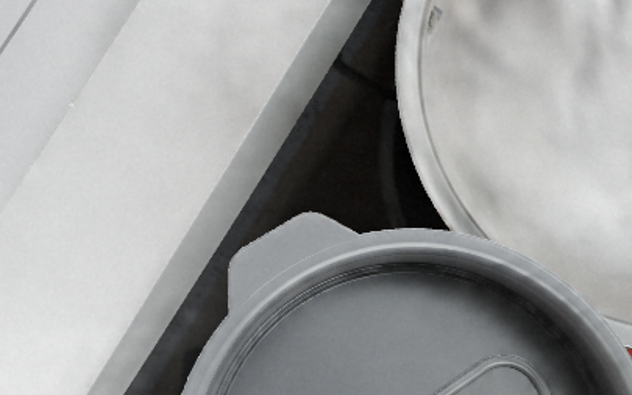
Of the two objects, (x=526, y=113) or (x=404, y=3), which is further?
(x=526, y=113)

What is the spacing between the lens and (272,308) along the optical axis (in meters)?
0.116

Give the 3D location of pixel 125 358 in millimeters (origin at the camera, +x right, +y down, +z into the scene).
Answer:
(-37, 32, 169)

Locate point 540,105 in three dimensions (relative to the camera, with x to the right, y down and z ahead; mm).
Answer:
(46, -19, 175)

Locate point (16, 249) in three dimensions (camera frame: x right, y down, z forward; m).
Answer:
(-0.061, 0.011, 0.178)

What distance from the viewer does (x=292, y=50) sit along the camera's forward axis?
0.607 feet

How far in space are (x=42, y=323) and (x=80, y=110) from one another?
4.5 centimetres

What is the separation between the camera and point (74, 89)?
18.2cm

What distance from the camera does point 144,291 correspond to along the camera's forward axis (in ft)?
0.578

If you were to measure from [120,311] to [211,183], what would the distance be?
0.032m

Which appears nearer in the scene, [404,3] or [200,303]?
[404,3]

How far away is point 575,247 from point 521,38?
44 mm

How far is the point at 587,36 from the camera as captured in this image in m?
0.178

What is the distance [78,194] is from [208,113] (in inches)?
1.24

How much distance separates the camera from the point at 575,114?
0.175 m

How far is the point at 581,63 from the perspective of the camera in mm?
177

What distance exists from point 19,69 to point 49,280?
4.4 centimetres

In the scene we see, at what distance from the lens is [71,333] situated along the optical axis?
17.5 cm

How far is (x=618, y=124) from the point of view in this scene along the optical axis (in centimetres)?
17.5

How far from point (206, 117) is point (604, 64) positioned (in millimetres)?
83
